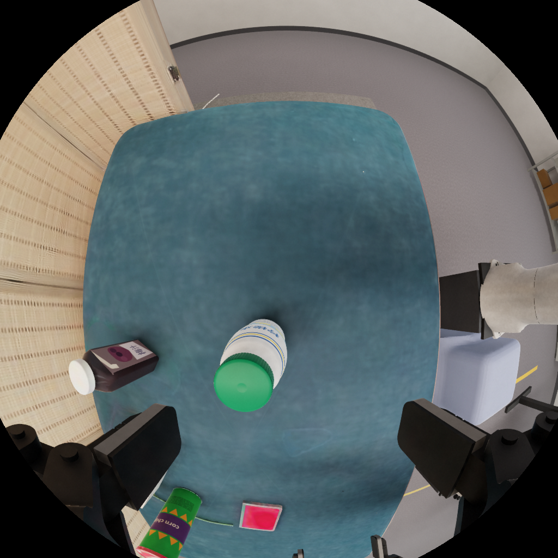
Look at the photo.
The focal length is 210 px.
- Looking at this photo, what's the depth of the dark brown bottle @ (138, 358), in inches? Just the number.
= 10.5
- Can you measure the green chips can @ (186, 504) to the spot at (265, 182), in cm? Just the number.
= 66.5
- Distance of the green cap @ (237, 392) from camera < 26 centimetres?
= Yes
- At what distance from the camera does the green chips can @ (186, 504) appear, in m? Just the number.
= 0.236
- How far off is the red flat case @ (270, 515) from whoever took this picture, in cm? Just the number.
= 26.5
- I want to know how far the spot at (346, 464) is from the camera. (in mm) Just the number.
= 291
